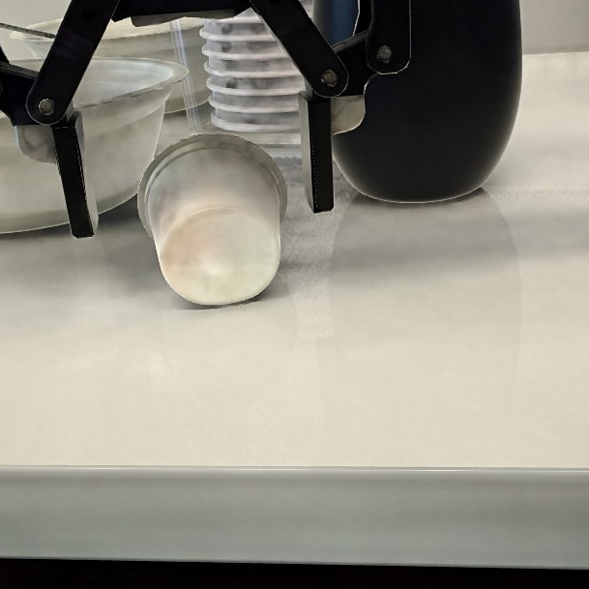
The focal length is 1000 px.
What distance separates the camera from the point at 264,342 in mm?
300

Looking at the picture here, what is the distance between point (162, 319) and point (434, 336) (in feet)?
0.290

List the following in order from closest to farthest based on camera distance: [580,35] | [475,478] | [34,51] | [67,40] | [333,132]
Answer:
[475,478], [67,40], [333,132], [34,51], [580,35]

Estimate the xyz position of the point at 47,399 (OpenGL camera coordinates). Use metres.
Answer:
(-0.067, -0.029, -0.277)

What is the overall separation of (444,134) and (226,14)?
0.120 metres

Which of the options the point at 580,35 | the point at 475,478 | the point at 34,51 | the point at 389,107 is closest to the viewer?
the point at 475,478

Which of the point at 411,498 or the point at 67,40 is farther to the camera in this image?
the point at 67,40

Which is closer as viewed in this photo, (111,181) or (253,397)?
(253,397)

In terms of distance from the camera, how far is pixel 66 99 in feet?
0.991

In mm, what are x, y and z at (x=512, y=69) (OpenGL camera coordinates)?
(87, 90, -396)

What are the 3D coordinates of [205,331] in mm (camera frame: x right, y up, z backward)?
(-28, -11, -312)

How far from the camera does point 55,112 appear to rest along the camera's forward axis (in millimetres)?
303

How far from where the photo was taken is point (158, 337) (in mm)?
311

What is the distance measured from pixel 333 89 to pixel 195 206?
0.056 m

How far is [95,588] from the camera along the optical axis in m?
0.269

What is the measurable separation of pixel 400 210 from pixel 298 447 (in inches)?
7.52

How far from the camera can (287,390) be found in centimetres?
27.0

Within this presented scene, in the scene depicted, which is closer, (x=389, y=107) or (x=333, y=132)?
(x=333, y=132)

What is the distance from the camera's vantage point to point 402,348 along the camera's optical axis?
11.36 inches

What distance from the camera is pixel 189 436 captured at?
0.823ft

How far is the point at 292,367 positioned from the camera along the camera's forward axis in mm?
283

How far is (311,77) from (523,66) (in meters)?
0.446

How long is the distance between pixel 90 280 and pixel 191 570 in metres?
0.129
